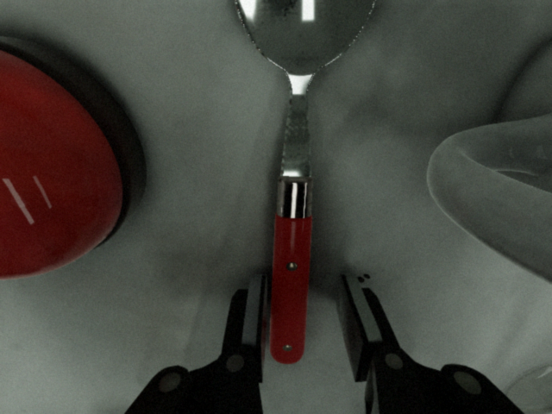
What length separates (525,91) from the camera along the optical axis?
0.273 feet

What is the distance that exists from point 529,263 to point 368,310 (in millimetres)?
65

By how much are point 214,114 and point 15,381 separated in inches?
7.73

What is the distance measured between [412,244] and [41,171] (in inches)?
5.02

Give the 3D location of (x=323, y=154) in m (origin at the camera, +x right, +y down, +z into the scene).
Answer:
(0.017, -0.019, 0.098)

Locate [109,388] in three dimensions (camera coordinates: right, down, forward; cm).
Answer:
(-9.9, 10.8, 16.2)

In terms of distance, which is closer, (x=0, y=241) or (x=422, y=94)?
(x=0, y=241)

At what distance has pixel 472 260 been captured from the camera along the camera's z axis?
121 mm

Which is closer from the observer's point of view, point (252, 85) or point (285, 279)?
point (252, 85)

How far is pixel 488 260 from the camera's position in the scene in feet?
0.399

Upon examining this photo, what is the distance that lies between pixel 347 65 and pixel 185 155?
0.061 m

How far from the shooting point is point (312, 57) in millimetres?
82

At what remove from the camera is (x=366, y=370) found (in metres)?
0.096

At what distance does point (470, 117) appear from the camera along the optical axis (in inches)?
3.66

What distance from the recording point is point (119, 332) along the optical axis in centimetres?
14.0

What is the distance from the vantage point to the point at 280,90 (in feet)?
0.289

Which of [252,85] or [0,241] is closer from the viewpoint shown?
[0,241]

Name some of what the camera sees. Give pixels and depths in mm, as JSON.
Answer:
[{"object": "red handled spoon", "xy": [279, 33], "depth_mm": 79}]
